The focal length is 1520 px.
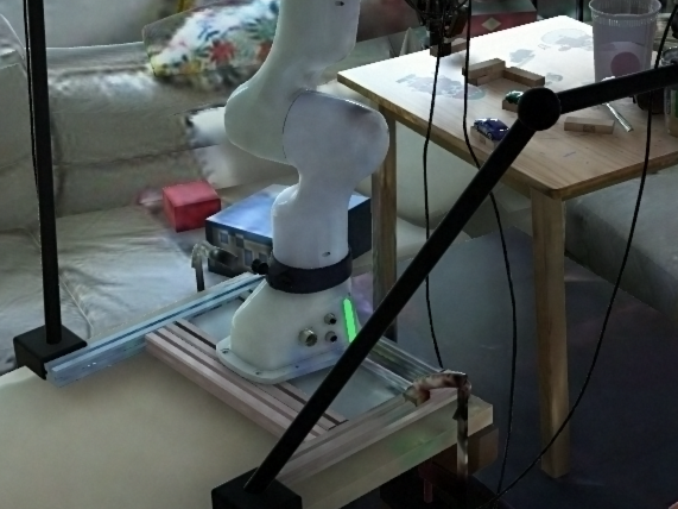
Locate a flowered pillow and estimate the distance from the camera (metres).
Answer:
(245, 42), 3.657 metres

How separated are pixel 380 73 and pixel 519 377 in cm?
60.4

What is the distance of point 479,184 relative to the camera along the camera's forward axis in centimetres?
167.9

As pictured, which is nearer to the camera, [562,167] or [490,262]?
[562,167]

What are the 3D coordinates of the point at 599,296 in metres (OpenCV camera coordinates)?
(0.514, 0.083, 3.010)

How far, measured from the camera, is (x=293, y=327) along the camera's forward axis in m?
2.177

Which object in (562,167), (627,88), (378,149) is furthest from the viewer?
(562,167)

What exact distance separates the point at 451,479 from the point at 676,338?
866 millimetres

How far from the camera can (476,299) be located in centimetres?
302.1

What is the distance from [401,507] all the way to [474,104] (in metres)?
0.837

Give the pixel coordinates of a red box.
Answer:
(177, 199)

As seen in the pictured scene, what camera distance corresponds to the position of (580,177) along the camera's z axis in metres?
2.235

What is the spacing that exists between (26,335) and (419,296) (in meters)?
0.968

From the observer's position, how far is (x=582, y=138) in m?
2.364

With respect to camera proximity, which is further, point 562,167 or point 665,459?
point 665,459

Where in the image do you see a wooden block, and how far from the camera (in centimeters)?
[476,68], 257.1 centimeters

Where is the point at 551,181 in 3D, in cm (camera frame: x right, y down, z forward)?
(31.1, -10.7, 222.8)

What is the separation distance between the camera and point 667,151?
2.307m

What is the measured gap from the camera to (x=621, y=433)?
258.6cm

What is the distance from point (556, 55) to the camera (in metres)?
2.699
